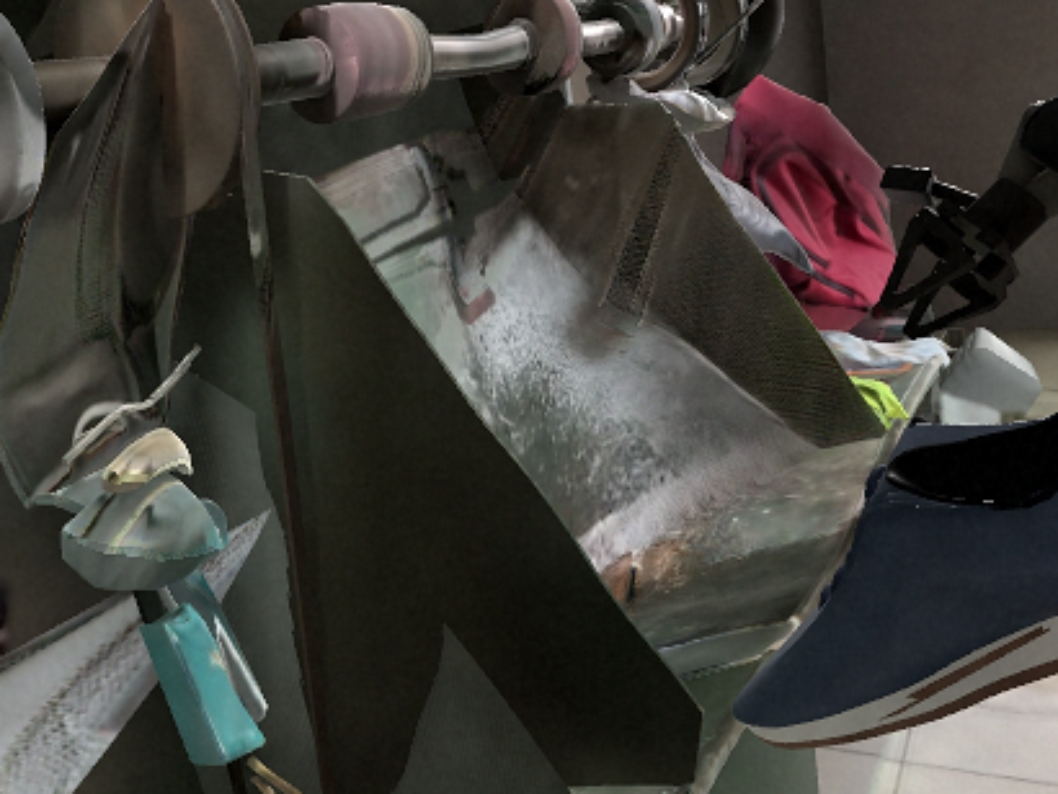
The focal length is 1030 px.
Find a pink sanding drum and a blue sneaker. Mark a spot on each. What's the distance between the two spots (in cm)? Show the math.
Pink sanding drum: at (390, 70), depth ≈ 69.3 cm
Blue sneaker: at (968, 601), depth ≈ 42.1 cm
Offset in the image plane ≈ 39.9 cm
Depth offset = 69.3 − 42.1 = 27.2 cm
Total distance = √(offset in the image plane² + depth offset²) = √(39.9² + 27.2²) = 48.3 cm
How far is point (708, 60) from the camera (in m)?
1.214
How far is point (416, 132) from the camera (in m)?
1.033
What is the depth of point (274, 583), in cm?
70.0
